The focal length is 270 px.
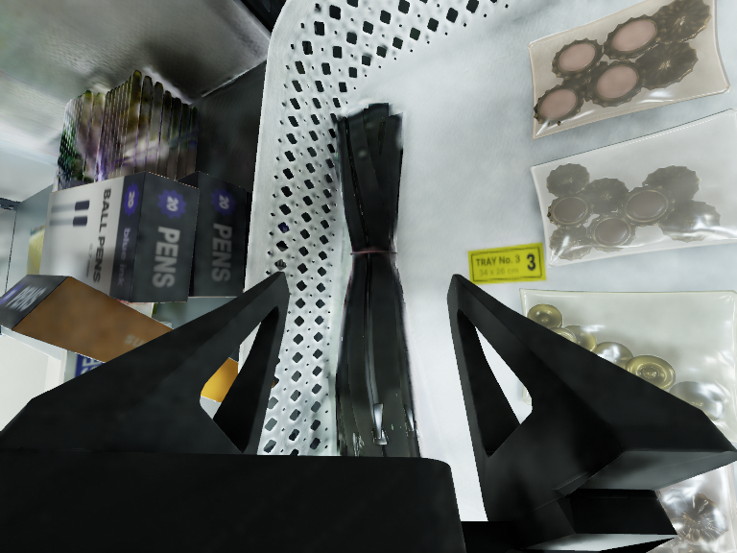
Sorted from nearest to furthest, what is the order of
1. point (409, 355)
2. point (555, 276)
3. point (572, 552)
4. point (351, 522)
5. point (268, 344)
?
point (351, 522), point (572, 552), point (268, 344), point (555, 276), point (409, 355)

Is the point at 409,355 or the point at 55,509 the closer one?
the point at 55,509

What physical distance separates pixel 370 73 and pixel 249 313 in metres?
0.207

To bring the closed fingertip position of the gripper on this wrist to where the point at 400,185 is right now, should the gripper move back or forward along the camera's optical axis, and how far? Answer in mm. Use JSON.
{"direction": "forward", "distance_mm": 75}

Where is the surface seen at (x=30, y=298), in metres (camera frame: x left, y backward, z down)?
(0.162, -0.131, 0.010)

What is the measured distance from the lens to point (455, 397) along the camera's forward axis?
162 millimetres

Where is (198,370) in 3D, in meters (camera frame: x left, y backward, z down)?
(0.038, -0.060, 0.021)

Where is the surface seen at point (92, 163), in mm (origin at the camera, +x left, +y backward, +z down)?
(338, -335, -138)

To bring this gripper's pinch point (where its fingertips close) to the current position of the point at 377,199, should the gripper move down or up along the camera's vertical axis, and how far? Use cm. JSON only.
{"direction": "up", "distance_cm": 5.4}

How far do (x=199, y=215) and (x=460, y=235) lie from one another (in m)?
0.159

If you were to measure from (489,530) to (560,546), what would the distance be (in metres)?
0.015

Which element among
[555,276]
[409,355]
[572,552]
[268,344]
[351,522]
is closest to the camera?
[351,522]

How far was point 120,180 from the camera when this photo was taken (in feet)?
0.493

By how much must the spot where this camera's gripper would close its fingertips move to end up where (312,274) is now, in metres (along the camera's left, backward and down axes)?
(0.040, -0.075, -0.005)

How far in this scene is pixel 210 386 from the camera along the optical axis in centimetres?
18.8

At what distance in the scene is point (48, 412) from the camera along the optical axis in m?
0.043

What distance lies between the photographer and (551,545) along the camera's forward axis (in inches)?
2.40

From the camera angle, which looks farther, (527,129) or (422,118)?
(422,118)

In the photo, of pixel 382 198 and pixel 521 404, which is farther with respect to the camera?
pixel 382 198

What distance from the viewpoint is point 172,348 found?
60mm

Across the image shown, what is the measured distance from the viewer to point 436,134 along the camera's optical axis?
0.599 feet

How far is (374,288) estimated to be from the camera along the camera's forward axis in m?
0.173

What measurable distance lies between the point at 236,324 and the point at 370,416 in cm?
11.3

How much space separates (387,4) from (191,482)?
0.769ft

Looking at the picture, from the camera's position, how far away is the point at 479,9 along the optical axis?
0.163m

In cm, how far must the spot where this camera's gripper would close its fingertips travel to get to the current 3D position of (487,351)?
8.8

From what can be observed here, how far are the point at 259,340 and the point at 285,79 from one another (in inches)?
6.63
